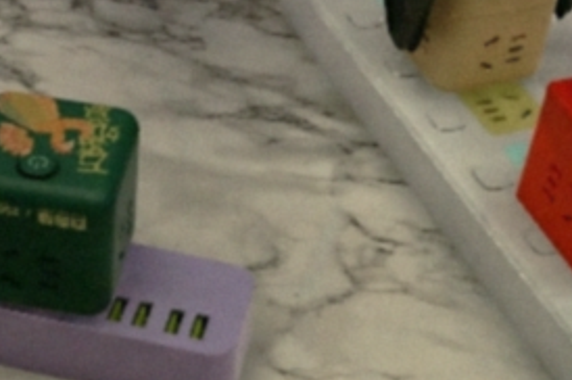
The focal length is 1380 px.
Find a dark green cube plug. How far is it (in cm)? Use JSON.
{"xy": [55, 226], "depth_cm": 47.8}
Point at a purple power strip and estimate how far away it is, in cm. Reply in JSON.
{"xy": [157, 347], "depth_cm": 50.3}
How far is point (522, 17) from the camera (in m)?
0.623
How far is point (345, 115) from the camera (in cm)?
67.0
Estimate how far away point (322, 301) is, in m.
0.569
